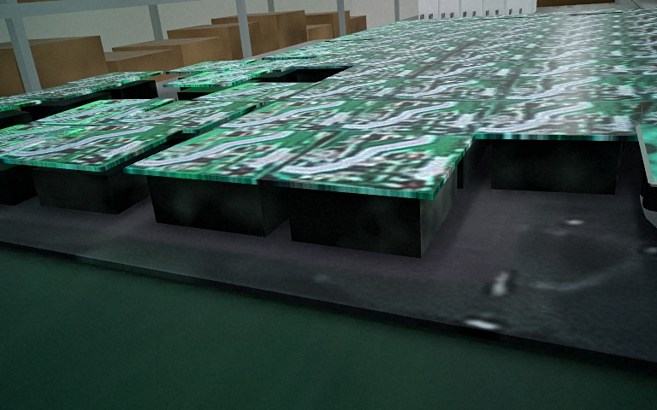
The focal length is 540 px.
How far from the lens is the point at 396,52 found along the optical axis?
345 millimetres

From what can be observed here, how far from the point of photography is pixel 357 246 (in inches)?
5.20

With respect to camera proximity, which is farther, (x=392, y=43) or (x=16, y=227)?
(x=392, y=43)

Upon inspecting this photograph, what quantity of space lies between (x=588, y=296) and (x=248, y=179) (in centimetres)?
8.0

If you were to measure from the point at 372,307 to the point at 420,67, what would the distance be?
0.638ft

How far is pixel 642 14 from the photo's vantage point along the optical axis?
0.438 metres

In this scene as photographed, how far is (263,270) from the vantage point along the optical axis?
127 mm

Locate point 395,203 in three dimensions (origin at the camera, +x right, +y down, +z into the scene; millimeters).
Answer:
(15, 0, 123)

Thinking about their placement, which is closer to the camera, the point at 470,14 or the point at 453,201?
the point at 453,201

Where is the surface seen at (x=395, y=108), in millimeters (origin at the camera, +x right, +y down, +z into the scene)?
(24, -35, 194)

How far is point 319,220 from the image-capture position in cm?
13.4

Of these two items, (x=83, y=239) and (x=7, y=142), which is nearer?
(x=83, y=239)

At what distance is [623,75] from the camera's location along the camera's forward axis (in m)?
0.214

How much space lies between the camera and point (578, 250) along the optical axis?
0.404ft

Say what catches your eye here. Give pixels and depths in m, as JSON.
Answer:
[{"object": "green pcb", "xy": [385, 120], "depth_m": 0.178}, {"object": "green circuit board", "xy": [67, 165], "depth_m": 0.161}]

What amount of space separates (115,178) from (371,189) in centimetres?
8.9

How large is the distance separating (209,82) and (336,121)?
141 millimetres

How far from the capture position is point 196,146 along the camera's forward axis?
167 millimetres
